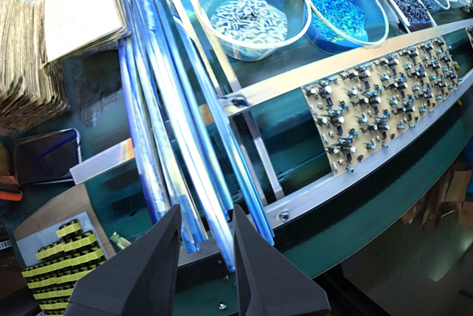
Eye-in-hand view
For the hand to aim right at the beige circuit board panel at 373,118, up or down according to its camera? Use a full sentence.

For the fingers to point right at the beige circuit board panel at 373,118, the wrist-cam view says move up.

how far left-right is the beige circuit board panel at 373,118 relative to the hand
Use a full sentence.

The side offset from the fingertips to the beige circuit board panel at 373,118 works out to 8.0 inches right.

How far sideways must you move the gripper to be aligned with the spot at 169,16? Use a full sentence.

The arm's lateral step to align the jaws with the spot at 169,16 is 2.9 inches left.

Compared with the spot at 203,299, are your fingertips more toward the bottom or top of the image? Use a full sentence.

The fingertips are closer to the top edge than the spot at 203,299.

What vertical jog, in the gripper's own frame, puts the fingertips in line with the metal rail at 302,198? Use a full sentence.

In the gripper frame, the vertical correction needed to align with the metal rail at 302,198 is 2.6 inches down.

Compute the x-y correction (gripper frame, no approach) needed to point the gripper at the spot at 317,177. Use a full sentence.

To center the spot at 317,177 on the tool axis, the gripper moves 5.8 inches right and 3.3 inches down.

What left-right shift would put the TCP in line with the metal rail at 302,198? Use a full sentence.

Centering the tool tip on the metal rail at 302,198 calls for a sideways translation of 3.9 inches right.

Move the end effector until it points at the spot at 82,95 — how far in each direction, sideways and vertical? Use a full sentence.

Aiming the tool tip at the spot at 82,95 without moving forward requires 8.4 inches left and 0.8 inches up.

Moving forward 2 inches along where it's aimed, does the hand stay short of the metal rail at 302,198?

yes

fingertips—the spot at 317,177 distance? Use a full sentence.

The gap from the gripper tips to the spot at 317,177 is around 8.6 inches.

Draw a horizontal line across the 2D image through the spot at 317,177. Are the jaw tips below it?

Yes.

